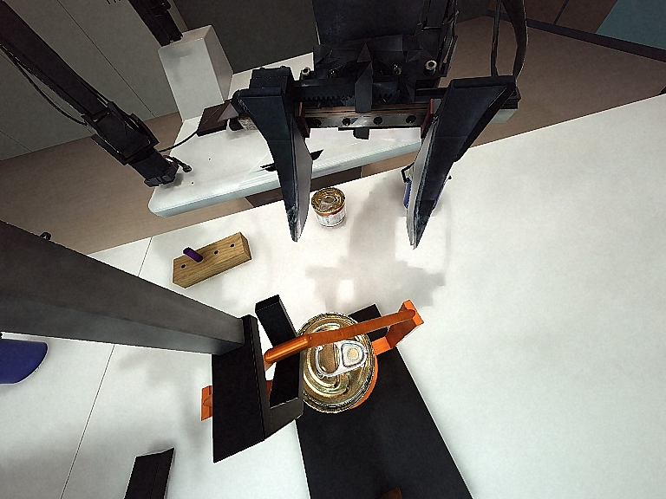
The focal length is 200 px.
[request] If I'm looking through this camera, how far away is the orange holder at pixel (403,328)?
[reply] 114 mm
[request] Nearer to camera: the peg block at pixel (190,270), or the can at pixel (345,405)?
[reply] the can
[request] Checking: how far is the spot at (118,326) from my camera right now?
[reply] 18 mm
[request] How far does the spot at (473,89) lie from the point of view of this shot?
[reply] 88 mm
